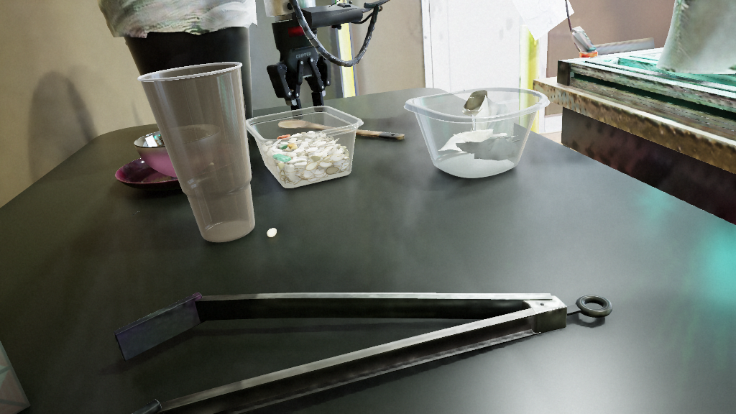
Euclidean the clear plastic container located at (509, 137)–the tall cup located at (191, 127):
36 cm
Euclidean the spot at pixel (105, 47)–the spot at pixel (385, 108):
75 cm
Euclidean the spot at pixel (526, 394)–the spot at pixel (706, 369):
11 cm
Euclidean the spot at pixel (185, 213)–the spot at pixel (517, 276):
41 cm
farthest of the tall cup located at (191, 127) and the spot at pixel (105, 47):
the spot at pixel (105, 47)
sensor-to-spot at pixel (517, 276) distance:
41 cm
